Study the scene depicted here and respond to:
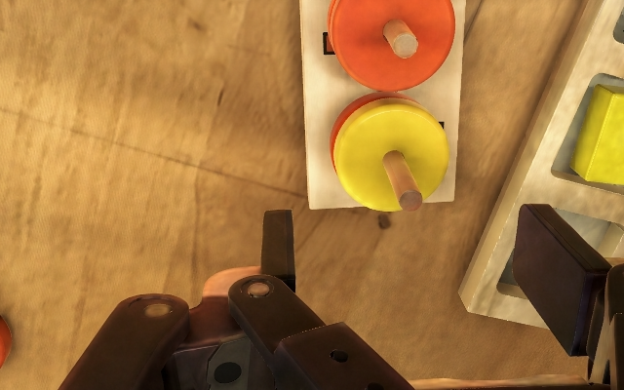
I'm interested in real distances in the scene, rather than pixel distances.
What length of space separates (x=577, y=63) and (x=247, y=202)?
0.126 m

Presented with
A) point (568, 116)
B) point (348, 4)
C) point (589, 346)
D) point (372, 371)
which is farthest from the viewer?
point (568, 116)

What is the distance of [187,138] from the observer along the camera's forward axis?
23.4cm

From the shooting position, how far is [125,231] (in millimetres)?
247

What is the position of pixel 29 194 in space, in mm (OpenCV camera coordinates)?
(-105, 0, 239)

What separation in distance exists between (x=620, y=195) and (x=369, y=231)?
94mm

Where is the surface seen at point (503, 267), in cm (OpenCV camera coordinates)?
(7.3, 2.8, 24.7)

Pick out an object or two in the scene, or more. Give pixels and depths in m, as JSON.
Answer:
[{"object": "yellow token", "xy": [370, 180], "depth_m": 0.209}]

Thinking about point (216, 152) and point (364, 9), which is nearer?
point (364, 9)

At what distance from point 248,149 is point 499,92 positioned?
3.69 inches

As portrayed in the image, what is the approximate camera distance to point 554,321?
0.147m

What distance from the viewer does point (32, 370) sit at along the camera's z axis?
271 mm

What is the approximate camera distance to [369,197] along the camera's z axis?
0.692 ft

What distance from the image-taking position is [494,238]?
24.5 centimetres

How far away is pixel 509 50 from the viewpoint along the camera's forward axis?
0.228 metres

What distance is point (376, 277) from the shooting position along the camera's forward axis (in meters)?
0.263

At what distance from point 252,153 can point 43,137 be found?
7.4cm

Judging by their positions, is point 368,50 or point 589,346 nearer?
point 589,346
